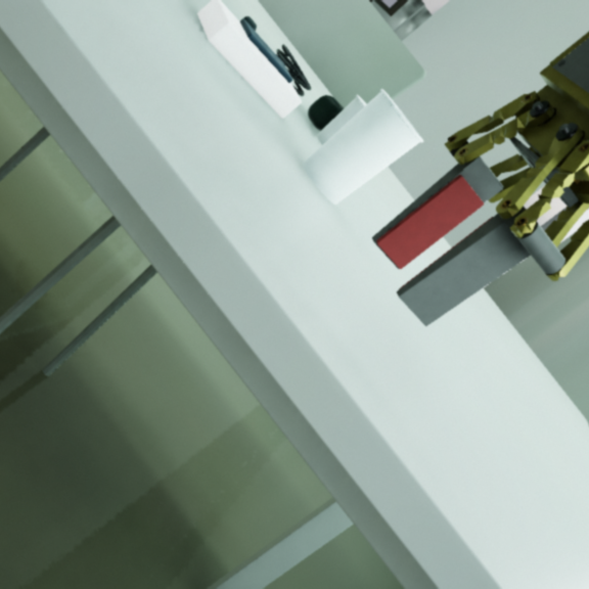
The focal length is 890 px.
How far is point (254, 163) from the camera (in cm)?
58.4
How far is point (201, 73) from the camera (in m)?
0.64
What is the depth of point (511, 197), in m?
0.40
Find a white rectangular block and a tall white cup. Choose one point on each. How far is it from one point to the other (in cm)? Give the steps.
White rectangular block: pixel (269, 78), depth ≈ 80.3 cm
Tall white cup: pixel (341, 171), depth ≈ 73.1 cm
Gap in the image plane ≈ 11.3 cm
Depth gap = 80.3 − 73.1 = 7.2 cm
Distance = √(gap in the image plane² + depth gap²) = √(11.3² + 7.2²) = 13.4 cm
